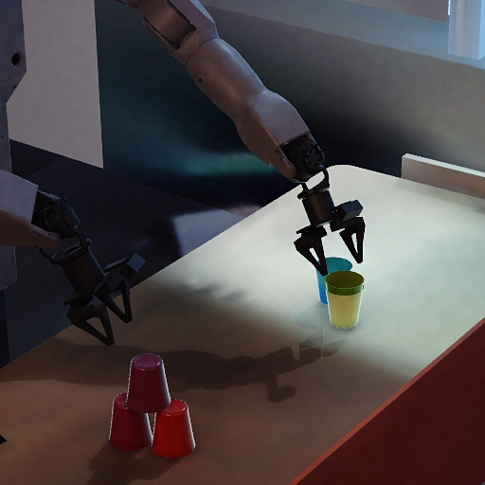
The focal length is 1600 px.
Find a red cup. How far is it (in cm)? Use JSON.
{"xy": [175, 424], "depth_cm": 272.8}
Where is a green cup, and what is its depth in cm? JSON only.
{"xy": [340, 283], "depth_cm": 317.2}
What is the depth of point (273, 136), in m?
3.095
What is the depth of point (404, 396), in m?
2.218
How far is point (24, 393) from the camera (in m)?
2.946
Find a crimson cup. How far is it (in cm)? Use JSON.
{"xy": [125, 434], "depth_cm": 275.9}
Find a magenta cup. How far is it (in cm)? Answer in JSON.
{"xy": [146, 371], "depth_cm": 269.9}
